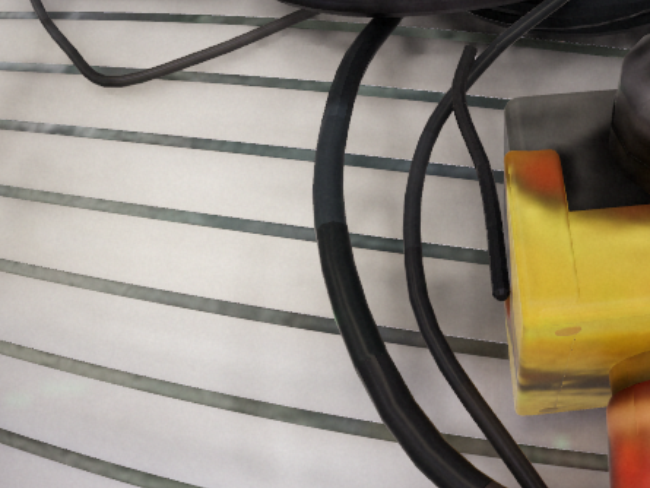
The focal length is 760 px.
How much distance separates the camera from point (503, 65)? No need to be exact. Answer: 10 inches.
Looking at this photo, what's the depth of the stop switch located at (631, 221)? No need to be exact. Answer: 6 inches.
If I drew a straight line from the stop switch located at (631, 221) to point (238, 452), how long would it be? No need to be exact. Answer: 5 inches.
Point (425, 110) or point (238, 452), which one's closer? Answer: Point (238, 452).
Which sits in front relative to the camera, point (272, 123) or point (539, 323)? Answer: Point (539, 323).
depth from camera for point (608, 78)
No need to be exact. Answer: 10 inches.
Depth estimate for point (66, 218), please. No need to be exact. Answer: 11 inches.
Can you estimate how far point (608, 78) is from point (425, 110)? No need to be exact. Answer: 3 inches.
